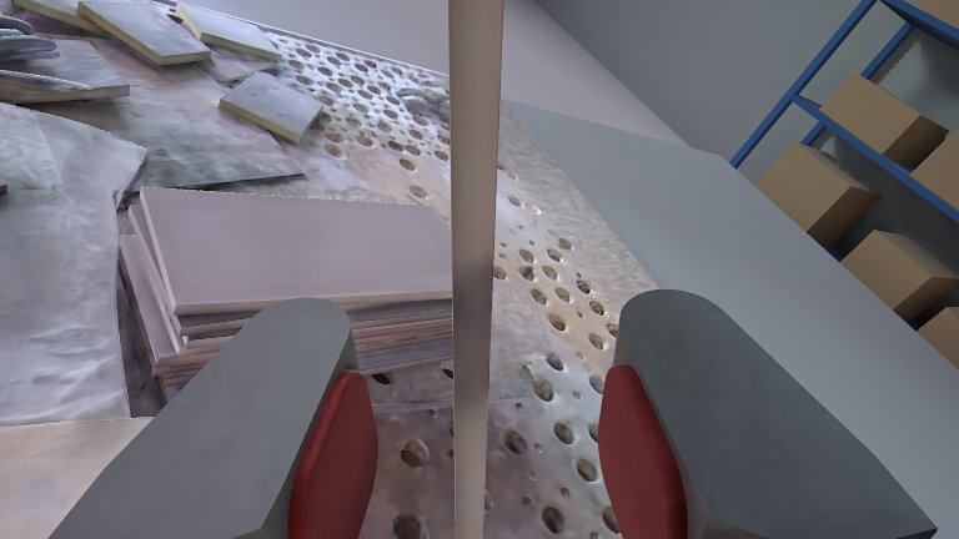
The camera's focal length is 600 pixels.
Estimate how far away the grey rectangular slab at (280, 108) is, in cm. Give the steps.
Physical span ~ 10.2 cm
Edges: (236, 86), (311, 124)
Span in the image = sqrt((311 - 236)**2 + (124 - 86)**2) = 84 px
Distance from the camera = focal length * physical span / span in the image = 600 * 10.2 / 84 = 72.9 cm
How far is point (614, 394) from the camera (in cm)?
10.2
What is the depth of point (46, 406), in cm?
34.3
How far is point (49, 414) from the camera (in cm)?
34.0
